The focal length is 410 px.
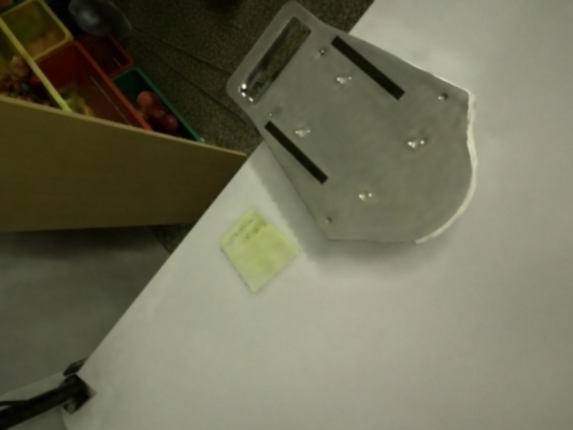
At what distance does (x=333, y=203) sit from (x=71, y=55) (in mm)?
976

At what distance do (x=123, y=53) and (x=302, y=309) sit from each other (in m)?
1.124

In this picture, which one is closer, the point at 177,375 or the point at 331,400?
the point at 331,400

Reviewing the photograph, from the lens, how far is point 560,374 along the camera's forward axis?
1.180 feet

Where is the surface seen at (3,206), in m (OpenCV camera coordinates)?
(-0.512, -0.015, 0.754)

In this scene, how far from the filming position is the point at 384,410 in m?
0.427

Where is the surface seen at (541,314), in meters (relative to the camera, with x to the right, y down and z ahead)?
(0.226, 0.088, 0.365)

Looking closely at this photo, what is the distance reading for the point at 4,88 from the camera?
0.824m

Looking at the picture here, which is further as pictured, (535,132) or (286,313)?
(286,313)

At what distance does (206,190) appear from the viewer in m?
1.217

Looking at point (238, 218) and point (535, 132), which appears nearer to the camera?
point (535, 132)

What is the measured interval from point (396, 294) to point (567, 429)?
181mm

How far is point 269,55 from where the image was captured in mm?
466

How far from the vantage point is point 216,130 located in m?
1.271

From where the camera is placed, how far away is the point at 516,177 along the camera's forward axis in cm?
37.2

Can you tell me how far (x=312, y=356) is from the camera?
461mm

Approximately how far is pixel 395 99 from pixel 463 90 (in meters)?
0.061
